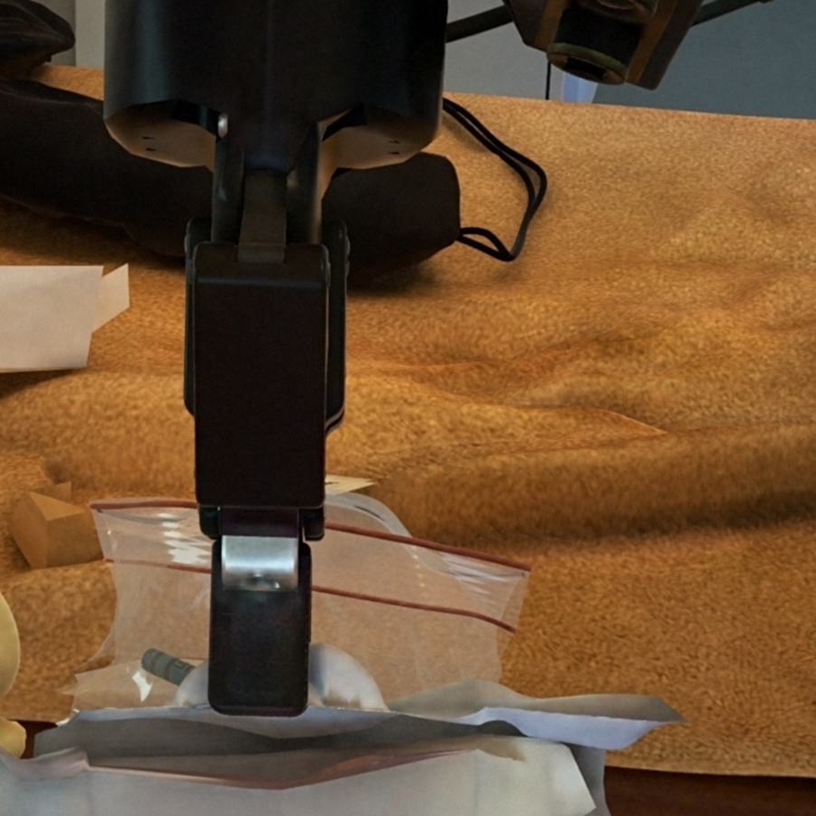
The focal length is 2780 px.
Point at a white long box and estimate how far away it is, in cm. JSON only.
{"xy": [32, 333], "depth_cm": 103.2}
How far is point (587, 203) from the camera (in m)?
1.280
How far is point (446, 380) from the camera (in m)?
1.072
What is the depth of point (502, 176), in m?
1.303
